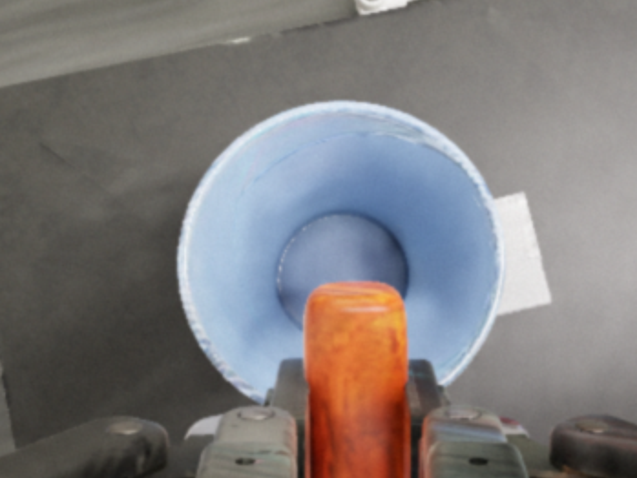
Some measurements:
Input: What is the depth value of the spot at <459, 466>?
Output: Somewhere near 12.0 centimetres.
Input: Need to know the nearer one: the spot at <320, 192> or the spot at <72, 51>.
Output: It's the spot at <320, 192>.
Input: What is the distance between the spot at <79, 128> and the spot at <320, 192>, measured point to point?
Output: Estimated: 11.3 centimetres.
Input: Depth ordering question: the spot at <79, 128> in front of the spot at <280, 469> relative to the camera? Reply YES or NO.
Output: NO
Input: Depth reading at the spot at <389, 449>?
Output: Maybe 17.5 centimetres.
Input: Estimate the camera's range to the spot at <77, 99>.
Output: It's about 42.1 centimetres away.
Input: Between the spot at <389, 449> and the spot at <77, 99>, how far is it?
Output: Approximately 28.7 centimetres.
